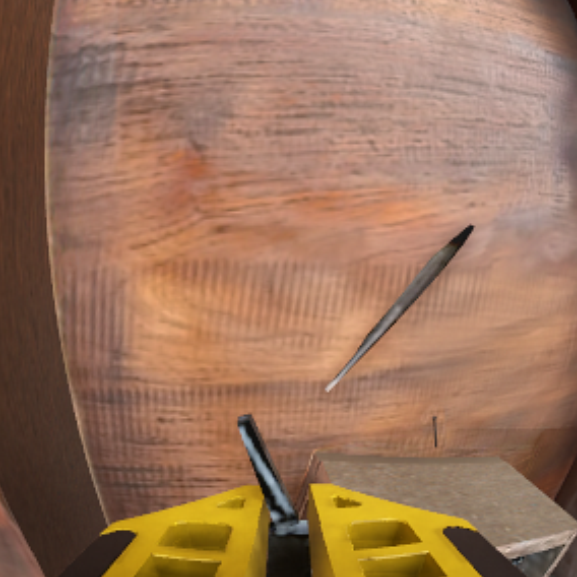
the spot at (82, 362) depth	19.5 cm
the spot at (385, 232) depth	21.1 cm
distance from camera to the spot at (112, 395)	20.2 cm
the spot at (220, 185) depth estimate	19.1 cm
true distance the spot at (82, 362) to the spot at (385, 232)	17.6 cm
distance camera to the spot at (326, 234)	20.5 cm
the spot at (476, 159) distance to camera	21.3 cm
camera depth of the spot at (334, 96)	19.2 cm
